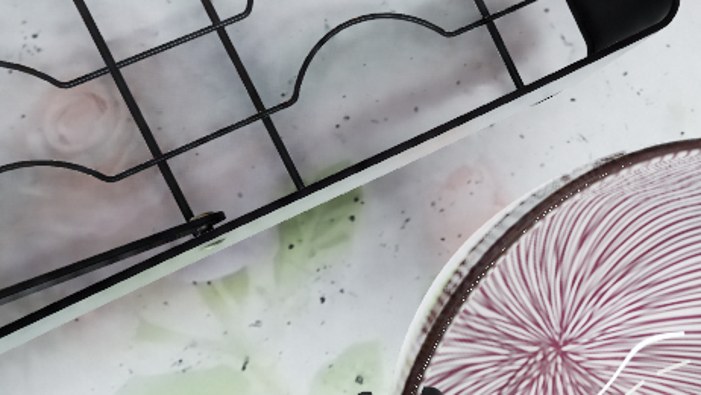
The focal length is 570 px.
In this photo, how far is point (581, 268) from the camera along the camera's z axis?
0.457ft

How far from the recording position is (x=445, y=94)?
9.11 inches

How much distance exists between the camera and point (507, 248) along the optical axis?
85mm

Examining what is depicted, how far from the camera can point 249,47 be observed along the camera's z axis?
22.7 cm

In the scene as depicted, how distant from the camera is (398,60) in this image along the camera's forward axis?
0.231m

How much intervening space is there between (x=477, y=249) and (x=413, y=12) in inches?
6.60

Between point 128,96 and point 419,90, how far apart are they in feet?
0.351

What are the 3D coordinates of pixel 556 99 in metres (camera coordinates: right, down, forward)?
(0.088, -0.041, 0.235)

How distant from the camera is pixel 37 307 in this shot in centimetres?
21.2

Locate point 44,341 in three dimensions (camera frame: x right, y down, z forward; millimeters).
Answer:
(-106, 51, 211)

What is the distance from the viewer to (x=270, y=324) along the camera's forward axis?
0.217 metres

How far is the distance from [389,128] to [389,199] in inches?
1.12

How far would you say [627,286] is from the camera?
5.57 inches

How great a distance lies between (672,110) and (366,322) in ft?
0.528

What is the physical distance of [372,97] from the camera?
0.229 metres

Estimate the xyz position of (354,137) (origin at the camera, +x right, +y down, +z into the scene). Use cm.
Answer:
(0.3, -2.3, 22.7)
